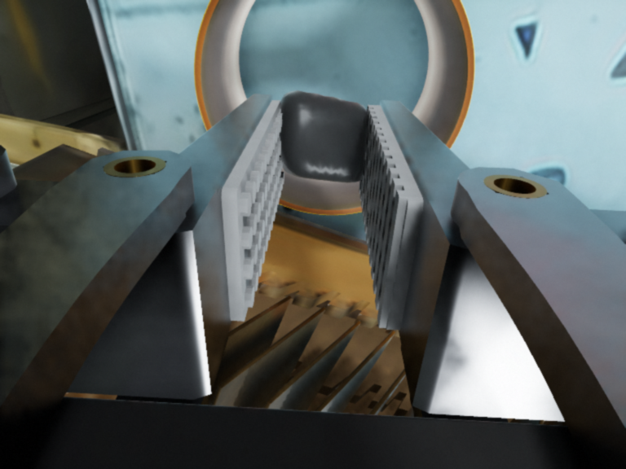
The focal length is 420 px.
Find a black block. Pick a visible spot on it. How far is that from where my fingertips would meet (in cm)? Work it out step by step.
Where the fingertips would meet: pixel (323, 149), depth: about 10.2 cm
Black block: pixel (330, 133), depth: about 9.4 cm
Forward = object depth - fingertip depth = 9.4 - 10.2 = -0.8 cm
Right of the fingertips: about 0.1 cm
Down from the fingertips: about -0.2 cm
Straight-line distance = sqrt(forward^2 + right^2 + down^2) = sqrt((-0.8)^2 + 0.1^2 + (-0.2)^2) = 0.8 cm
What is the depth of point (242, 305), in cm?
6.1
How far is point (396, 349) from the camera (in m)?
0.228
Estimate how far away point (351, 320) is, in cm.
23.7
